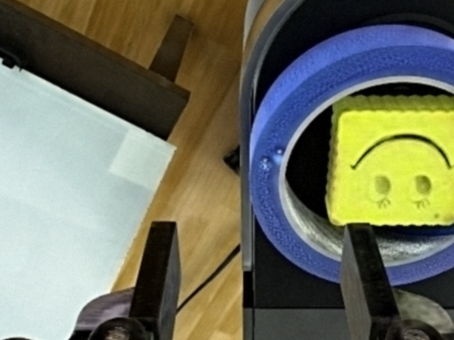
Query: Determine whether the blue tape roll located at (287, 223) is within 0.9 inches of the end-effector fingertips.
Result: No.
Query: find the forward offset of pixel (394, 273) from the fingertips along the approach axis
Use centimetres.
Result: 4.2 centimetres.
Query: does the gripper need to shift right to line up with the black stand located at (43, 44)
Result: No.
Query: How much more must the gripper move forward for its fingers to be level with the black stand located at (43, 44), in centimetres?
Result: 18.0 centimetres.
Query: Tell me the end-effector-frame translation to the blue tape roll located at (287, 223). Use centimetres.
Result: Right: 1.1 centimetres / down: 2.3 centimetres / forward: 4.2 centimetres.
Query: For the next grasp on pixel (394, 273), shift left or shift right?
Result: Right.
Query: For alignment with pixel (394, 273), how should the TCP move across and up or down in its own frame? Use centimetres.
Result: Right: 5.6 centimetres / down: 4.8 centimetres.
